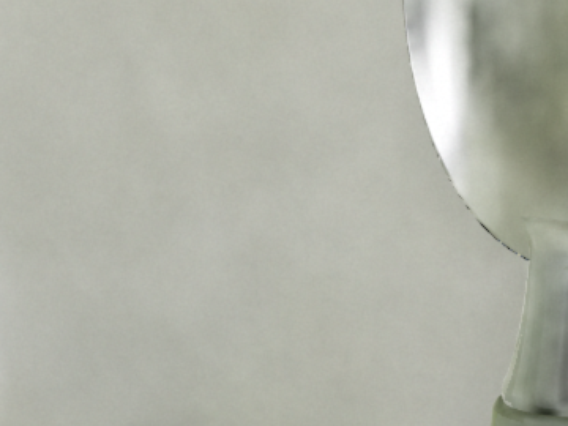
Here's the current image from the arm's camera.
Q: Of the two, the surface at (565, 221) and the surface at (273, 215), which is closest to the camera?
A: the surface at (565, 221)
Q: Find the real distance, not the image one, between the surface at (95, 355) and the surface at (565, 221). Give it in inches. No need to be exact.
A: 5 inches
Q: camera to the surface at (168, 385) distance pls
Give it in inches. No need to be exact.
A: 8 inches
